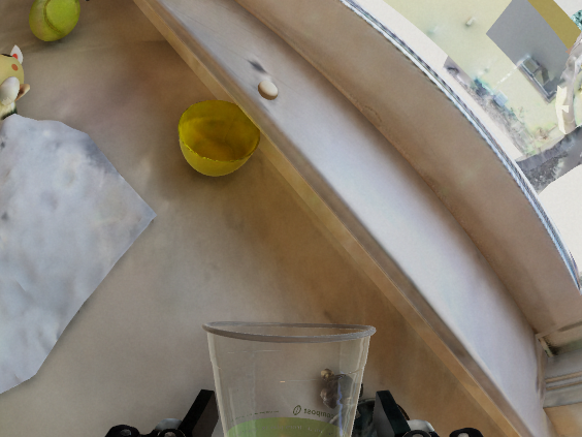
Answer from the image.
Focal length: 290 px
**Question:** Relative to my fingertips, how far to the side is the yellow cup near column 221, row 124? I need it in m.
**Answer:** 0.063 meters to the left

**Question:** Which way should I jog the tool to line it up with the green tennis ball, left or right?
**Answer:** Left

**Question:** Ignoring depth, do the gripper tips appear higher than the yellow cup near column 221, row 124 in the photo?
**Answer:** No

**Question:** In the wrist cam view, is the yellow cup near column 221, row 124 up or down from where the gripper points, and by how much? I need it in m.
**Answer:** 0.176 meters up

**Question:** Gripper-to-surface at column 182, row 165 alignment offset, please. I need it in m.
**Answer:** 0.090 meters to the left, 0.139 meters up

